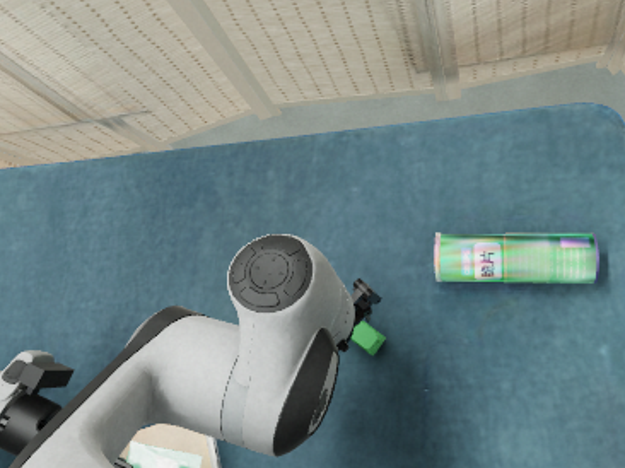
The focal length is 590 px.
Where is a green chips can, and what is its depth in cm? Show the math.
Position in the image: (559, 251)
Edges: (441, 257), (598, 257)
Span in the image = 598 - 441 = 157 px
Actual span: about 20.1 cm
Distance from the camera = focal length * actual span / span in the image = 590 * 20.1 / 157 = 75.5 cm
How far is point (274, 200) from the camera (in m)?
0.97
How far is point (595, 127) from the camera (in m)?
0.88
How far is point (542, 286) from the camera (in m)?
0.82
